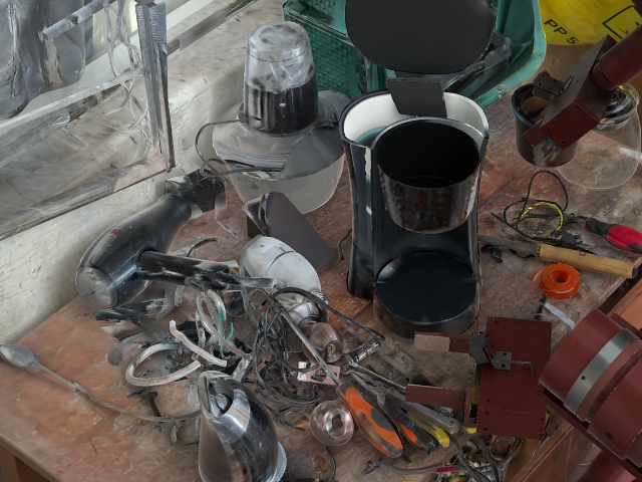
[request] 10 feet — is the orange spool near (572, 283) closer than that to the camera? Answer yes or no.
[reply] Yes.
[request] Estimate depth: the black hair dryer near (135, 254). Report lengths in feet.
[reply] 6.5
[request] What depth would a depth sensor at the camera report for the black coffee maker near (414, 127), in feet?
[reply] 6.1
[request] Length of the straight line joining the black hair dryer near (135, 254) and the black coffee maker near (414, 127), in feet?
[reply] 1.3
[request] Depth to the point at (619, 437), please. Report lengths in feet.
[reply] 4.2
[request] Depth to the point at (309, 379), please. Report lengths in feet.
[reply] 6.1
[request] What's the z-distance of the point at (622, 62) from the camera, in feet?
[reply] 5.9
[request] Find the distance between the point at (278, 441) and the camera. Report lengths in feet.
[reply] 6.0
